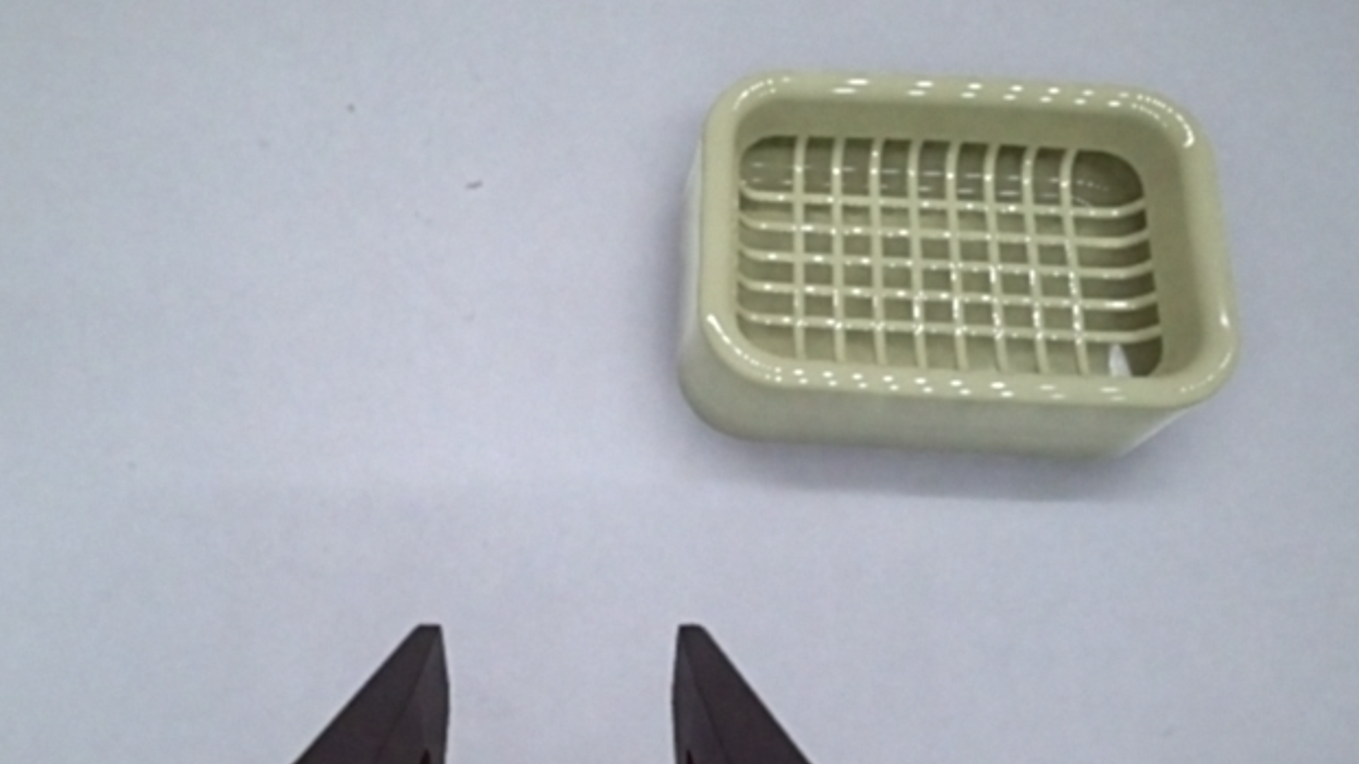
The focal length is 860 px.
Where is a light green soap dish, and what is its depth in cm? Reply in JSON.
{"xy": [1027, 422], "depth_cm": 19.9}
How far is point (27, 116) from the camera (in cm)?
24.8
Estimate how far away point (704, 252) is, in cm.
19.8
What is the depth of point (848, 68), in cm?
25.1
